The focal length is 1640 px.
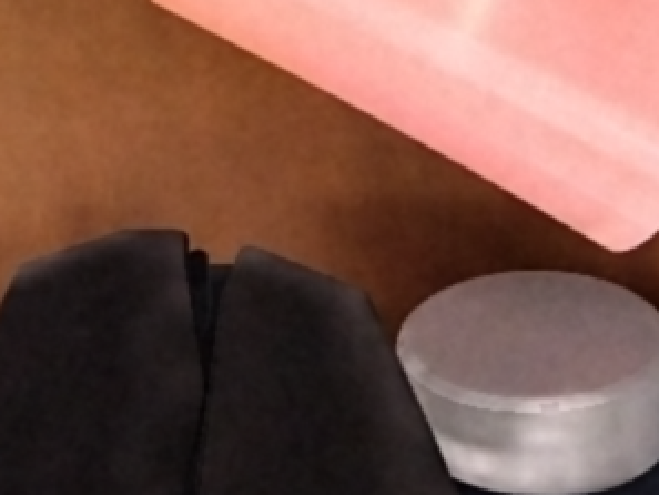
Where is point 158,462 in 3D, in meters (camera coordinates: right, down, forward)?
(-0.008, 0.010, 0.075)

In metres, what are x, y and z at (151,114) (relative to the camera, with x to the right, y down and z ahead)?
(-0.020, -0.015, 0.186)

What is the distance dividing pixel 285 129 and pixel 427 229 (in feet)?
0.069

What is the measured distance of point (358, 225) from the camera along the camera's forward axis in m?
0.193

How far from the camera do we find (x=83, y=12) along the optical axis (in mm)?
180

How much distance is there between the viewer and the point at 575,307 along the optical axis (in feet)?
0.573

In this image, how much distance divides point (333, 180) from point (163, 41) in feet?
0.085

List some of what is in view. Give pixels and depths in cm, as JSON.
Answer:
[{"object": "pink cup", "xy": [571, 1], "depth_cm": 13.9}]

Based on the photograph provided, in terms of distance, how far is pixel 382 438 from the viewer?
76 mm

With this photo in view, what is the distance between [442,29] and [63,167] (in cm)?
6.4

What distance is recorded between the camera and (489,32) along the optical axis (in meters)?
0.141

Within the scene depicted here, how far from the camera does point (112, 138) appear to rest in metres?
0.188

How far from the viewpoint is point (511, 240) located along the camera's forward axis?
0.194 metres

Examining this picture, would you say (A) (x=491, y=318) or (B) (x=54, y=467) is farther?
(A) (x=491, y=318)

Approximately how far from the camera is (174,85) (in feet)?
0.606

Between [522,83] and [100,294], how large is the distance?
0.065 metres
